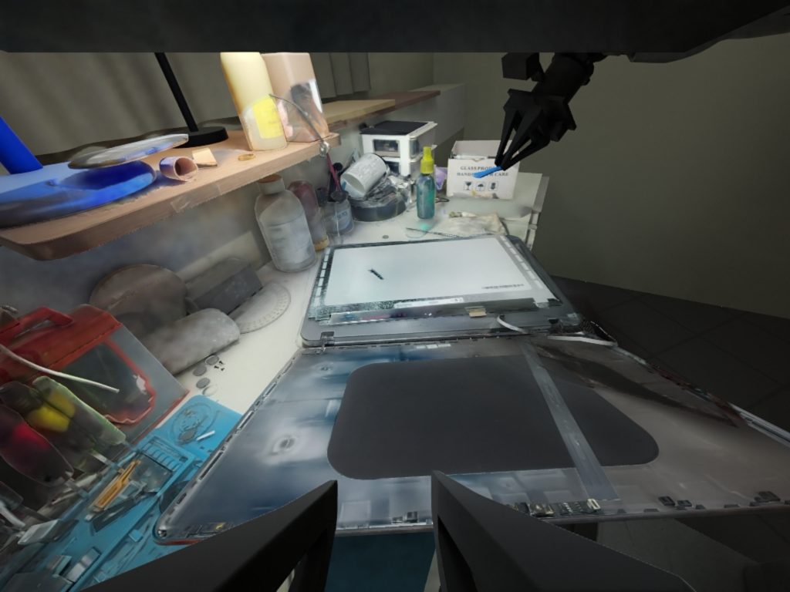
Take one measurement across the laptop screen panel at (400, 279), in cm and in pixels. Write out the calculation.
True size ~ 35.6 cm
Endpoints: (314, 286), (532, 269)
Size in the image = sqrt((532 - 314)**2 + (286 - 269)**2) = 219 px
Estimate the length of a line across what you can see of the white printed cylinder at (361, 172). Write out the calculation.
True size ~ 6.9 cm
Endpoints: (353, 163), (374, 187)
Size in the image = sqrt((374 - 353)**2 + (187 - 163)**2) = 32 px
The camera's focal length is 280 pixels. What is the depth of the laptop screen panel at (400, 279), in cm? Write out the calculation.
Distance from the camera = focal length * true size / size in the image = 280 * 35.6 / 219 = 45.5 cm
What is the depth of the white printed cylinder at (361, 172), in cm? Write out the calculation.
Distance from the camera = focal length * true size / size in the image = 280 * 6.9 / 32 = 60.4 cm
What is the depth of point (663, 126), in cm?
126.2
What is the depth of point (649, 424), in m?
0.20
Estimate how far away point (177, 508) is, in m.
0.16
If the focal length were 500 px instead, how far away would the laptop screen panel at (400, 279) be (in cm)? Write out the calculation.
Distance from the camera = focal length * true size / size in the image = 500 * 35.6 / 219 = 81.3 cm
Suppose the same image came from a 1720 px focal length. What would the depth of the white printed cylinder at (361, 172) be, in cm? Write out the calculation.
Distance from the camera = focal length * true size / size in the image = 1720 * 6.9 / 32 = 370.9 cm
